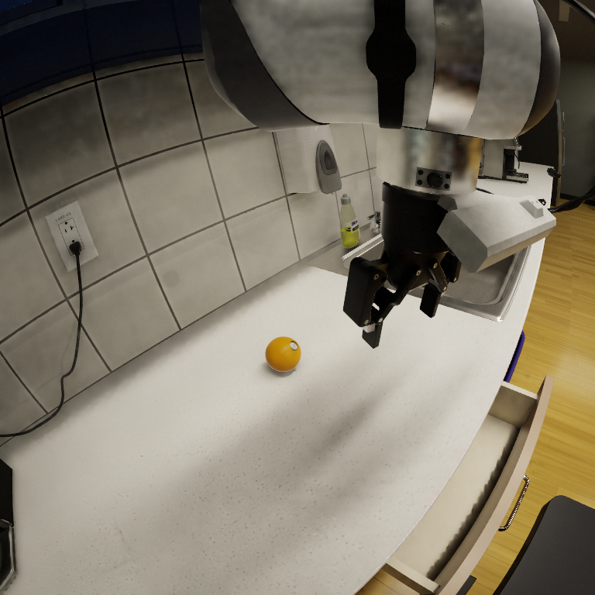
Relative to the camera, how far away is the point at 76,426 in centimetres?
43.8

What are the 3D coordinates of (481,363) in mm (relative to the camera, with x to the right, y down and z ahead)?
(301, 108, 409)

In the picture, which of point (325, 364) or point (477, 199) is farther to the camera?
point (325, 364)

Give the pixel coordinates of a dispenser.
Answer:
[323, 173]

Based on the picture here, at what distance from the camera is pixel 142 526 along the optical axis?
0.890ft

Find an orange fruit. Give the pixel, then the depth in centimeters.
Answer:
[282,355], 46.8 centimeters

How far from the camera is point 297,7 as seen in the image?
0.243 feet

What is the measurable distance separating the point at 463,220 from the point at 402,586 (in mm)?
1175

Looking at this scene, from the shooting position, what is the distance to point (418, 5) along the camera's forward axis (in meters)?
0.062

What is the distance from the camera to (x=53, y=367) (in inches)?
18.56

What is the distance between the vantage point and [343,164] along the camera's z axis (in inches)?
35.21

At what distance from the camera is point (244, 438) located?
0.391 meters

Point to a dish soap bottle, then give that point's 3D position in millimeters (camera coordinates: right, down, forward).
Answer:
[346, 224], at (145, -215, 842)

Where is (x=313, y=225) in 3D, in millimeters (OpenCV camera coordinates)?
(48, -218, 880)

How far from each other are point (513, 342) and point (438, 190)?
403mm

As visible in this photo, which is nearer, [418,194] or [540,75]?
[540,75]

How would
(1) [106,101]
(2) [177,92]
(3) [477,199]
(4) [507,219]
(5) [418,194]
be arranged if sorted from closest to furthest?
(4) [507,219] → (3) [477,199] → (5) [418,194] → (1) [106,101] → (2) [177,92]

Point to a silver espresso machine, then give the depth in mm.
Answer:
(492,164), 1421 mm

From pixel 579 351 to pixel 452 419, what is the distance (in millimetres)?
1769

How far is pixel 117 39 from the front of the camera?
11.36 inches

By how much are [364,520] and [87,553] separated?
0.382 m

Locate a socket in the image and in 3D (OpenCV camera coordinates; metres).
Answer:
(69, 225), at (-0.437, -0.139, 0.435)
